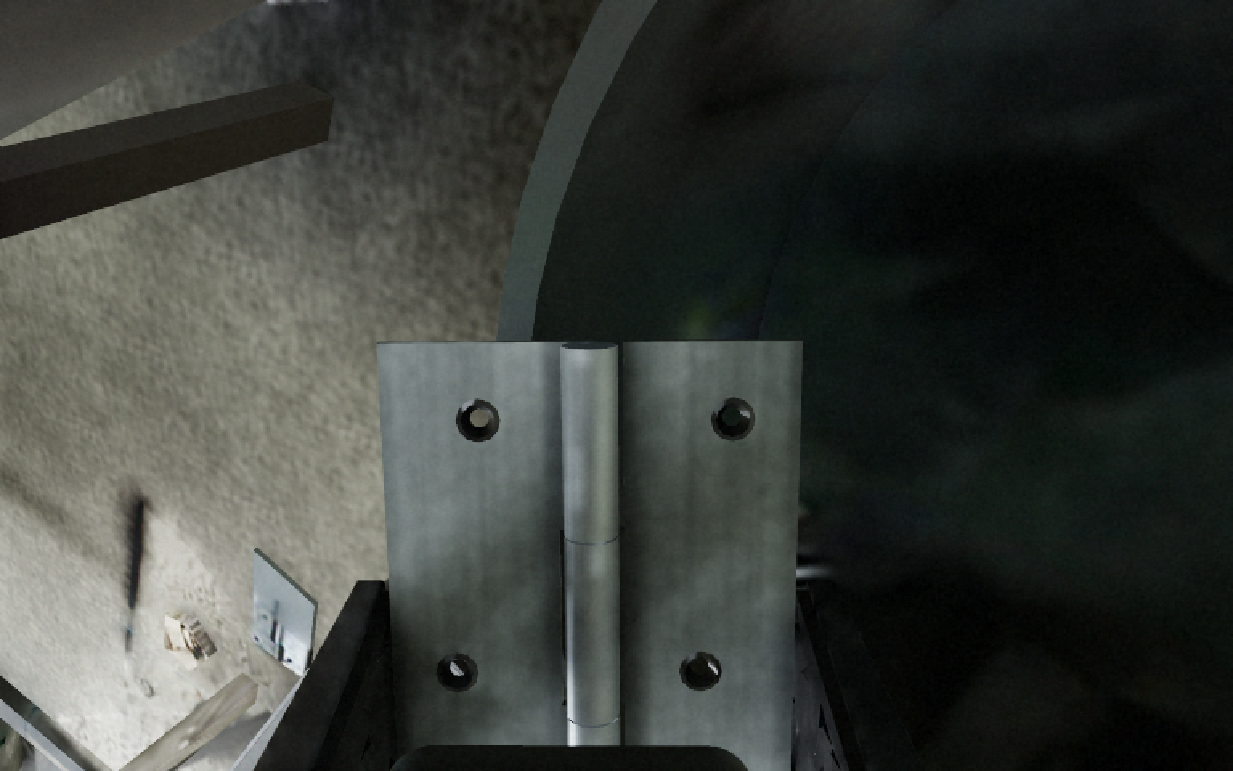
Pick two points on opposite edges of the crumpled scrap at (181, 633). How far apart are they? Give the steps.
Physical size ≈ 6.0 cm
Edges: (165, 617), (206, 659)
Size in pixels = √((206 - 165)² + (659 - 617)²) = 59 px
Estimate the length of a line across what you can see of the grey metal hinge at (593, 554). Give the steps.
Physical size ≈ 5.6 cm
Edges: (387, 554), (795, 554)
Size in pixels = 795 - 387 = 408 px
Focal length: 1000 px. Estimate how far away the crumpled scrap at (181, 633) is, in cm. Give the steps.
Distance = focal length · physical size / size in pixels = 1000 · 6.0 / 59 = 101.7 cm
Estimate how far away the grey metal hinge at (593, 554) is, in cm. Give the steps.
Distance = focal length · physical size / size in pixels = 1000 · 5.6 / 408 = 13.7 cm
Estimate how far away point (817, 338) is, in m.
0.224
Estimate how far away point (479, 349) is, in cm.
13.2
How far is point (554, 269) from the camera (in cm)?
18.6
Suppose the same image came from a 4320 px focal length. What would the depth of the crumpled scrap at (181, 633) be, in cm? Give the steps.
Distance = focal length · physical size / size in pixels = 4320 · 6.0 / 59 = 439.3 cm
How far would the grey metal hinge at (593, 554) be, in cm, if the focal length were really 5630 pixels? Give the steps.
Distance = focal length · physical size / size in pixels = 5630 · 5.6 / 408 = 77.3 cm
